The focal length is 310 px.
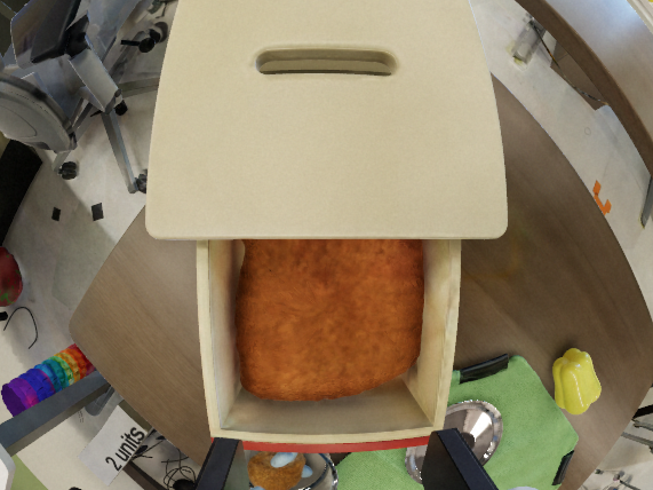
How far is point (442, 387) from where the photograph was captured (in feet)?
0.413

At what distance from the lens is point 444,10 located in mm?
112

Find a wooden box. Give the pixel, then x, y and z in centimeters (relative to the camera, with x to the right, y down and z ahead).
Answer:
(279, 50), at (-1.9, -8.1, 11.1)

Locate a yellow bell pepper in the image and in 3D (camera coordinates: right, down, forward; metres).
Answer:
(576, 380), at (0.225, 0.119, 0.194)

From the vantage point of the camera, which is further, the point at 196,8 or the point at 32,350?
the point at 32,350

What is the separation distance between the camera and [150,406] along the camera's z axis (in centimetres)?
21.4

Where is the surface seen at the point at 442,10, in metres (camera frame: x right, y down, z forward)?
(0.057, -0.113, 0.112)

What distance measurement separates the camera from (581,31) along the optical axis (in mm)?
101

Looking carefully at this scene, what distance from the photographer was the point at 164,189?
0.109 m

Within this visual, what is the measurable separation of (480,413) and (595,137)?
149.4 cm

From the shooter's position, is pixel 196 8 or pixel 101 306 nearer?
pixel 196 8

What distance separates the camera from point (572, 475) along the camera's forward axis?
0.233 metres

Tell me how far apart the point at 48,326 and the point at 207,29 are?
1.371m

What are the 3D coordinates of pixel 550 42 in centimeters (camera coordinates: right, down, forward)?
(108.7, -96.4, 98.5)

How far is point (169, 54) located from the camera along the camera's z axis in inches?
4.27

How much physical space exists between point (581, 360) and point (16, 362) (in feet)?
6.044

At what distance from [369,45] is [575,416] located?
0.402 metres

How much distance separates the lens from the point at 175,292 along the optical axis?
217 mm

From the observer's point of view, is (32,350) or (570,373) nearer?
(570,373)
